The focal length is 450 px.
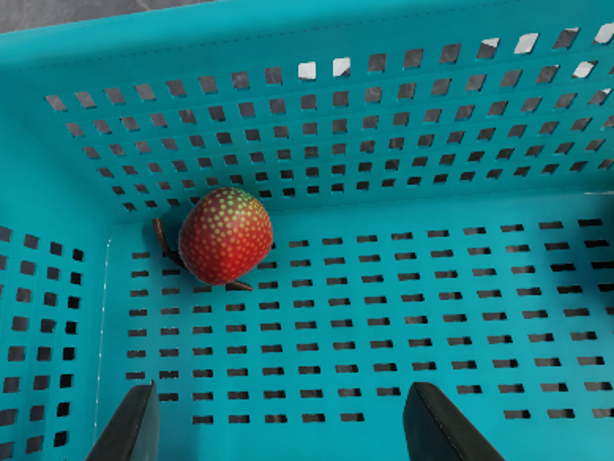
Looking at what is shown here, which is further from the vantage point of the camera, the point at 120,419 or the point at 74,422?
the point at 74,422

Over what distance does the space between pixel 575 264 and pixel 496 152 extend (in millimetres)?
62

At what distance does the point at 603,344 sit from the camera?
0.653 ft

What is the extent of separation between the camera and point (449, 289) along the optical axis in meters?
0.205

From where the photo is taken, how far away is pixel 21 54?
11.9 cm

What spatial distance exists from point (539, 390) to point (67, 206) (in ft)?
0.673

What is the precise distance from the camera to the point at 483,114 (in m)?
0.164

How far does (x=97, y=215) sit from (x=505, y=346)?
0.602 ft

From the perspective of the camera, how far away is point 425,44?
0.438 ft

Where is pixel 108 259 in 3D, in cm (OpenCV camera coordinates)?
(-9.9, 1.4, 20.8)

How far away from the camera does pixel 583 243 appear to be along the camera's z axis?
210 mm

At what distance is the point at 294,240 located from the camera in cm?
21.1

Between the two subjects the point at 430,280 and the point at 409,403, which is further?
the point at 430,280

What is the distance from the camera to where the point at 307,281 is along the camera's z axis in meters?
0.209

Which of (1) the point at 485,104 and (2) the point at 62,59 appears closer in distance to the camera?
(2) the point at 62,59

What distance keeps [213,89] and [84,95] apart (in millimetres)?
78

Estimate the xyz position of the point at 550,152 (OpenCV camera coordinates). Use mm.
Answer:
(91, -31, 188)
